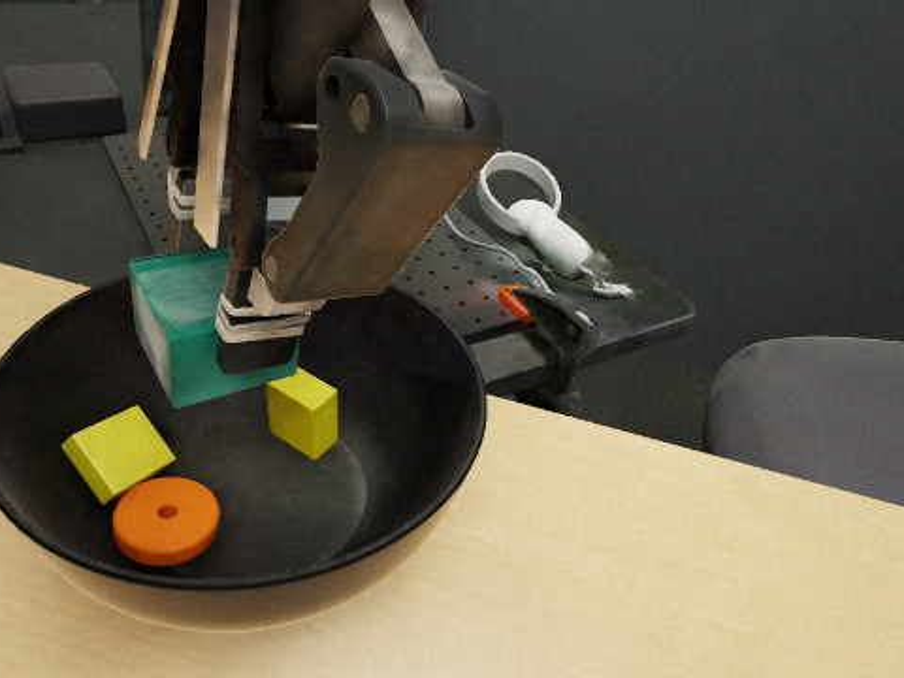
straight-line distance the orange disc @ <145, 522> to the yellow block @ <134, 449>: 1.3 inches
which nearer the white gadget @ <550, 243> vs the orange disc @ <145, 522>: the orange disc
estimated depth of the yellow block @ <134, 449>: 10.6 inches
